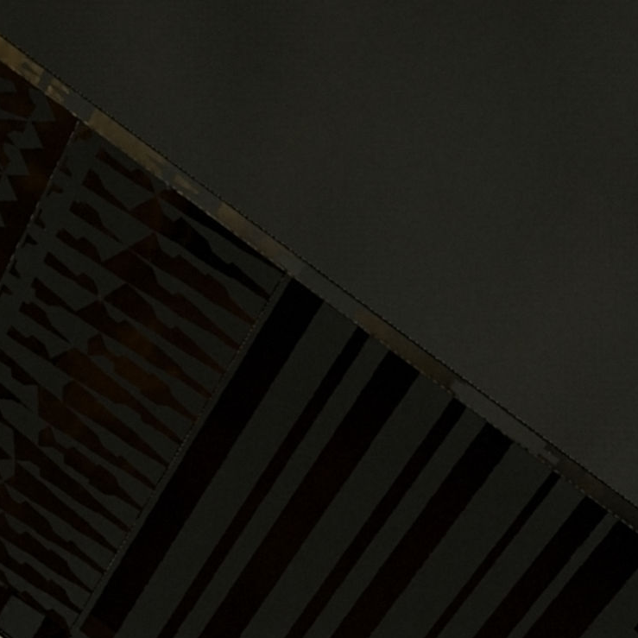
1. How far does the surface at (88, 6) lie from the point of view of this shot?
~11.1 feet
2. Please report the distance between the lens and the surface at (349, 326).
~11.4 feet
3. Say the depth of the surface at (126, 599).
~13.1 feet
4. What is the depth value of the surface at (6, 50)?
~11.5 feet
